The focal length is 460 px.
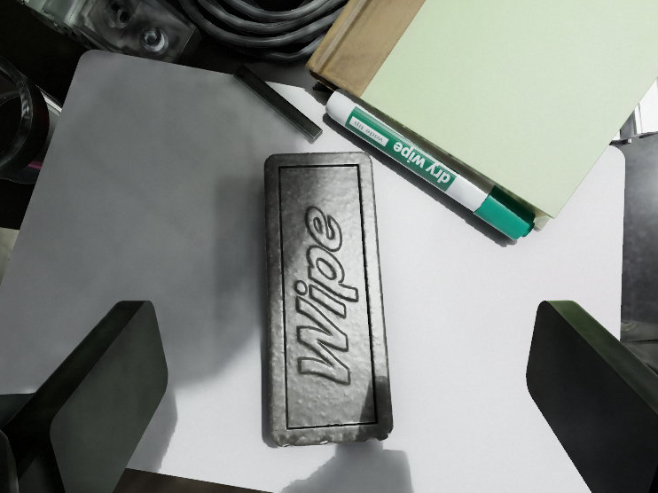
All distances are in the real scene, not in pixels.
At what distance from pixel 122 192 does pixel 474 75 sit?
180 millimetres

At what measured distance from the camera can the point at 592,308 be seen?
229mm

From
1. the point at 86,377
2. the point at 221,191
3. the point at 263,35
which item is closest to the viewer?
the point at 86,377

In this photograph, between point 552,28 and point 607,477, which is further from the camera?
point 552,28

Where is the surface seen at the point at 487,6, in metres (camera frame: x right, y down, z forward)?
(0.075, -0.113, 0.215)

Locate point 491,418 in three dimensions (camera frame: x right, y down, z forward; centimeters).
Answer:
(7.6, 8.1, 21.4)

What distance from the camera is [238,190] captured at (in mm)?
233

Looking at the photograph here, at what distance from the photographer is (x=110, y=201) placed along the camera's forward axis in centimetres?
22.8

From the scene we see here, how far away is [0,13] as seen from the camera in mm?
281

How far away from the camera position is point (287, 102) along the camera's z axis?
9.45 inches

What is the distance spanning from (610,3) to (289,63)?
170 millimetres

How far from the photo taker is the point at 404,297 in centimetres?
22.5

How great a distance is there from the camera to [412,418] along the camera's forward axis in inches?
8.34

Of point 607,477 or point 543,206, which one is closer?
point 607,477

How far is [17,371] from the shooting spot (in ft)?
0.682

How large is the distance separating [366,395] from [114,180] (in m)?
0.161

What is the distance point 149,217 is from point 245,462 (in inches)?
4.89
